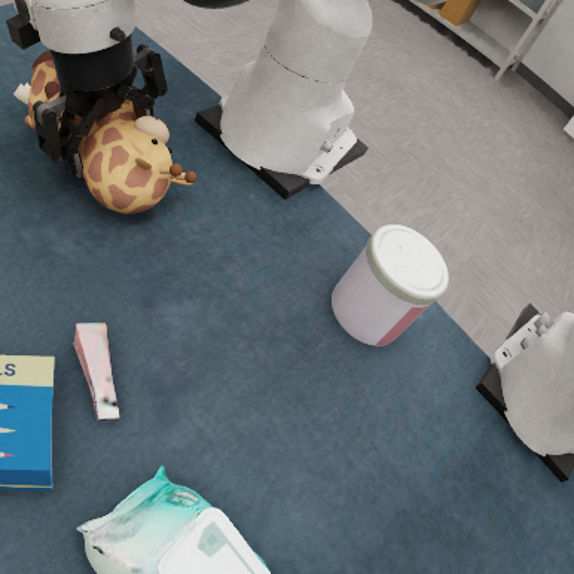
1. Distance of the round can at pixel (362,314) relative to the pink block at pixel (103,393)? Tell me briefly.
27.9 cm
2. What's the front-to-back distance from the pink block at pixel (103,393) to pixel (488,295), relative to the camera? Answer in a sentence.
I'd say 155.4 cm.
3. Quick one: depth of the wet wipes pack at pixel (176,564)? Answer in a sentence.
The depth is 35.4 cm.
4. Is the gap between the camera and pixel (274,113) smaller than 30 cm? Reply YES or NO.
NO
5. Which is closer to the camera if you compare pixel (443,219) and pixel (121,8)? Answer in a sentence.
Pixel (121,8) sits closer.
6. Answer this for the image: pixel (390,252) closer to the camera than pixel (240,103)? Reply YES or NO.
YES
